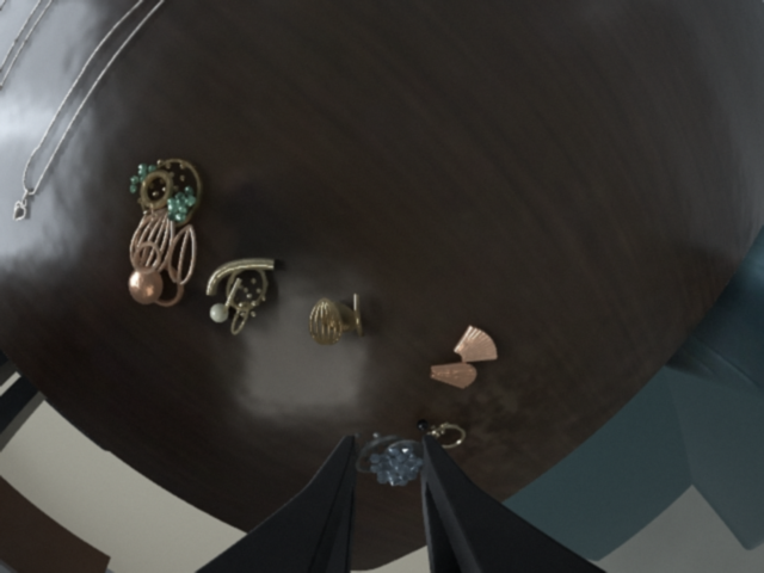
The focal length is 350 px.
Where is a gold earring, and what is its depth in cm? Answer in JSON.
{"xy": [333, 315], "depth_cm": 13.1}
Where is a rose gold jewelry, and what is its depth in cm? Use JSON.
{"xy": [149, 290], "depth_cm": 11.7}
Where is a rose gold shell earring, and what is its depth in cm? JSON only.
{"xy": [466, 376], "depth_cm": 15.5}
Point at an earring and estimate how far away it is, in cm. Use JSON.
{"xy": [166, 199], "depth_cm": 10.8}
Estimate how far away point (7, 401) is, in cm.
33.8
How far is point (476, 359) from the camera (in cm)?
15.3
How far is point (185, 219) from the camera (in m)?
0.117
